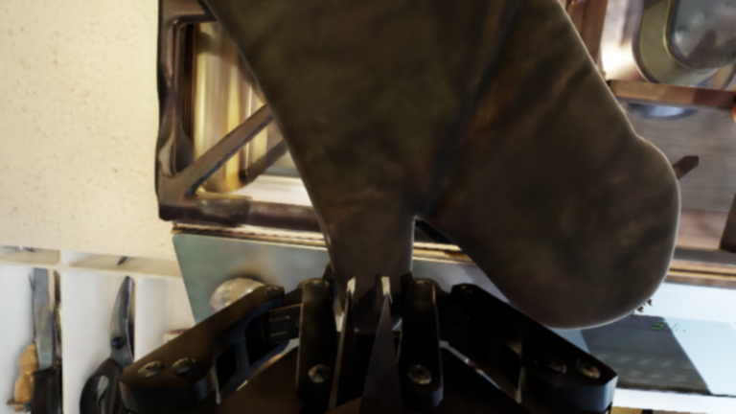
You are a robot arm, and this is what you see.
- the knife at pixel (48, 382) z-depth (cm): 36.0
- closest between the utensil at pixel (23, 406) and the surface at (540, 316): surface at (540, 316)
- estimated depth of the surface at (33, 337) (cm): 37.9
